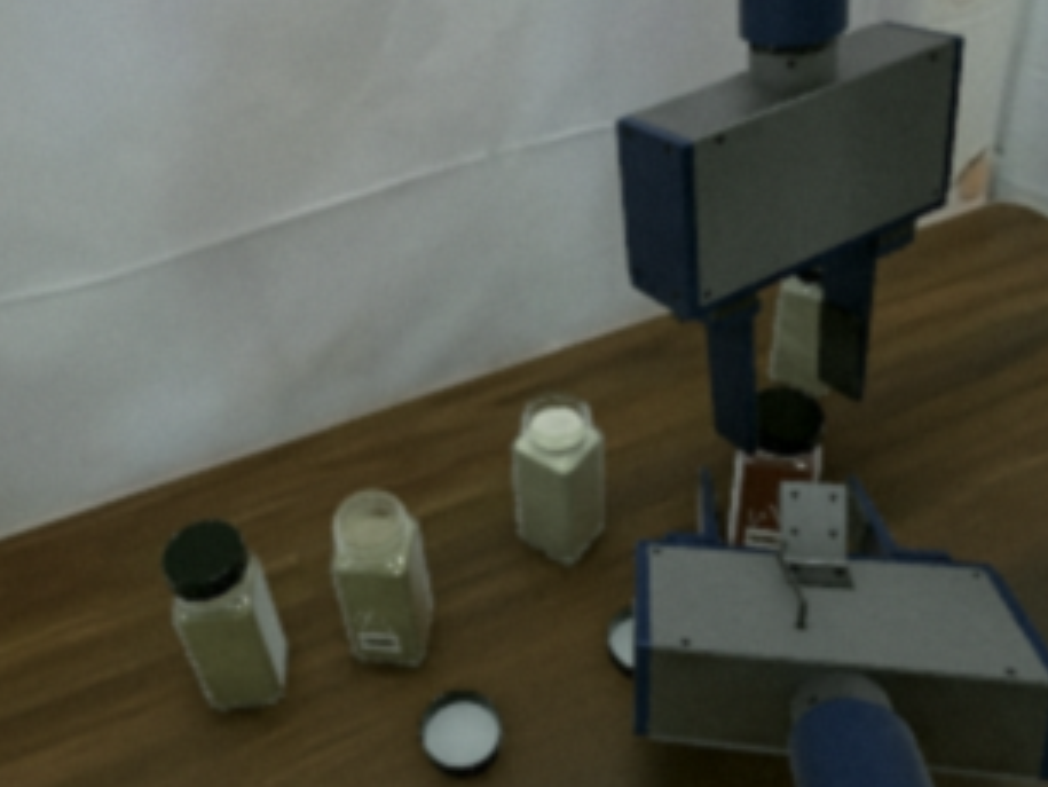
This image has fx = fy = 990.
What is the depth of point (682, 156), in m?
0.386
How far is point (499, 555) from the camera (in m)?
0.588
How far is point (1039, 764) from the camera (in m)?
0.366
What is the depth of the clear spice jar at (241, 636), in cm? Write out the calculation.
Actual size ≈ 5.0 cm
Edges: (189, 659), (277, 621)
Size in the image = √((277 - 189)² + (659 - 621)²) = 96 px
Depth = focal length · actual size / size in the image = 990 · 5.0 / 96 = 51.6 cm
